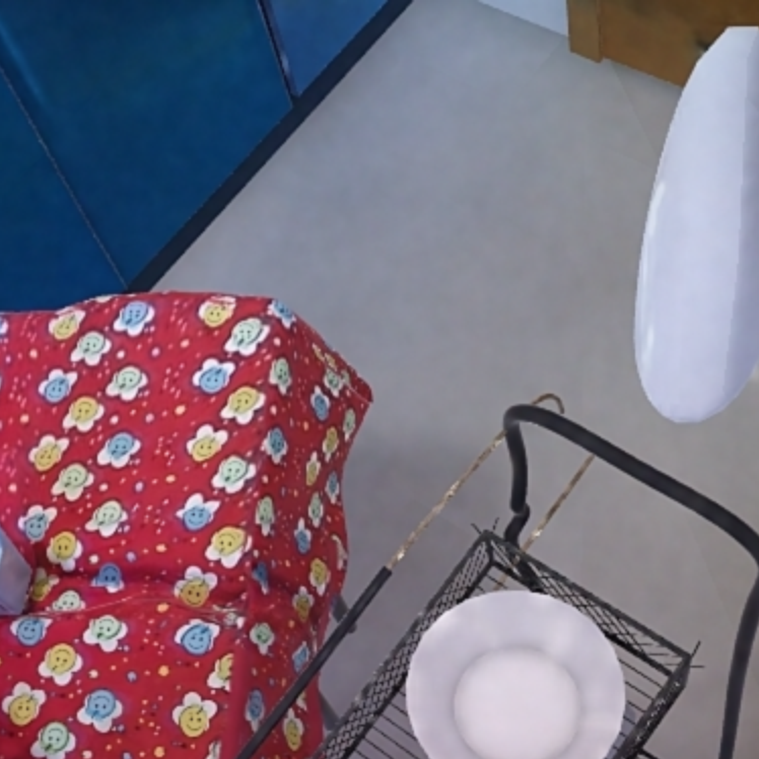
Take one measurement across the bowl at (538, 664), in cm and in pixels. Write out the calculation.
Actual size ≈ 16.0 cm
Edge pixels: (405, 695), (624, 695)
Apparent size = 624 - 405 = 219 px
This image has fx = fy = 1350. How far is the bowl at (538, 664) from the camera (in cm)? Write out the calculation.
Depth = focal length * actual size / apparent size = 1350 * 16.0 / 219 = 98.6 cm
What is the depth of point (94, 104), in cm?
195.8
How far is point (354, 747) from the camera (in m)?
1.055
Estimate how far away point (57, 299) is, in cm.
212.4
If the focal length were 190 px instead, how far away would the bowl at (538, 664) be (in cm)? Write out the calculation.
Depth = focal length * actual size / apparent size = 190 * 16.0 / 219 = 13.9 cm
